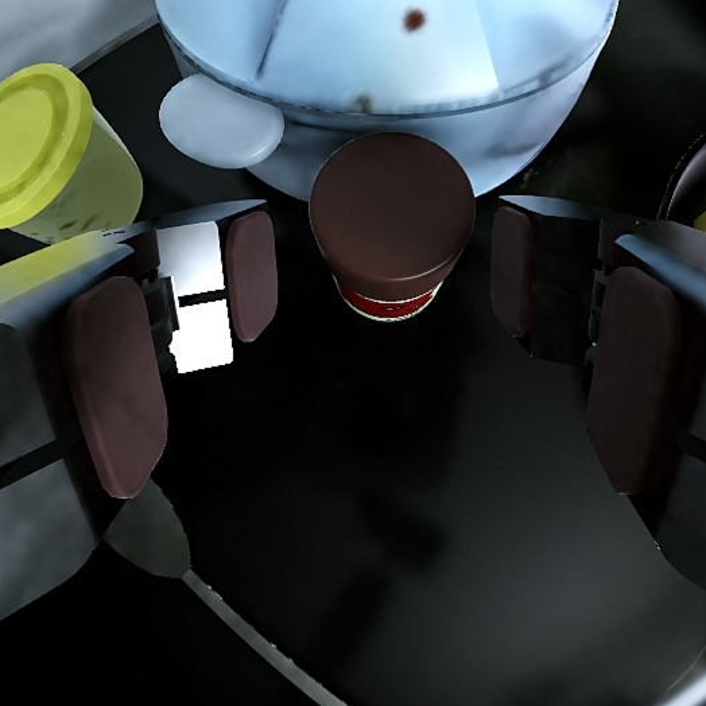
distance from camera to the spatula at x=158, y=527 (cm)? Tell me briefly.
The camera is 24.6 cm from the spatula at x=158, y=527.
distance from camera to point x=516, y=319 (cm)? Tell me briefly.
The camera is 11.3 cm from point x=516, y=319.
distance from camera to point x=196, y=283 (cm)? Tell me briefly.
The camera is 10.7 cm from point x=196, y=283.
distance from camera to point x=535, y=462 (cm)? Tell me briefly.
The camera is 24.2 cm from point x=535, y=462.
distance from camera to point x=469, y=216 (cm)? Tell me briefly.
The camera is 15.6 cm from point x=469, y=216.
